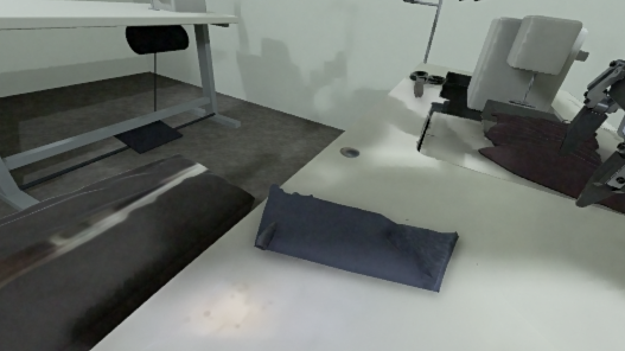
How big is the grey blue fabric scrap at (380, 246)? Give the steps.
Physical size ≈ 15.4 cm
Endpoints: (262, 215), (448, 264)
Apparent size = sqrt((448 - 262)^2 + (264 - 215)^2) = 192 px
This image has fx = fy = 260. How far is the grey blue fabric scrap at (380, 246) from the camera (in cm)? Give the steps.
Depth = focal length * physical size / apparent size = 260 * 15.4 / 192 = 20.9 cm
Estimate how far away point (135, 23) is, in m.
1.125
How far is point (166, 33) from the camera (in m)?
1.586
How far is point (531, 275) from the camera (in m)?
0.216
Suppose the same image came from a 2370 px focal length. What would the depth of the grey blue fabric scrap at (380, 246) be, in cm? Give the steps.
Depth = focal length * physical size / apparent size = 2370 * 15.4 / 192 = 190.1 cm
